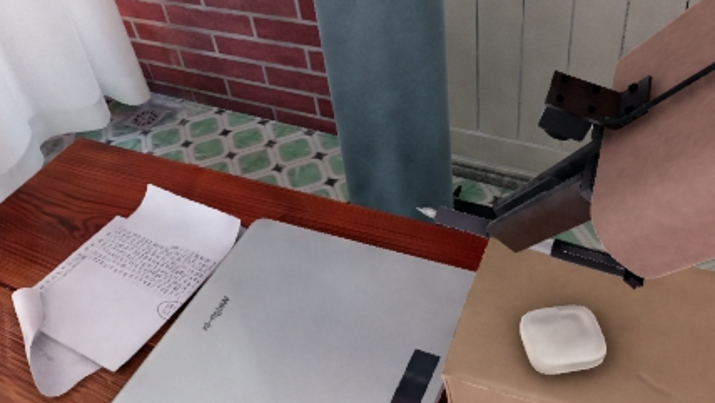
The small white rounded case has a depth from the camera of 42 centimeters.
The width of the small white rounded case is 5 centimeters.
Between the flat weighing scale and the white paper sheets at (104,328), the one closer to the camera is the flat weighing scale.
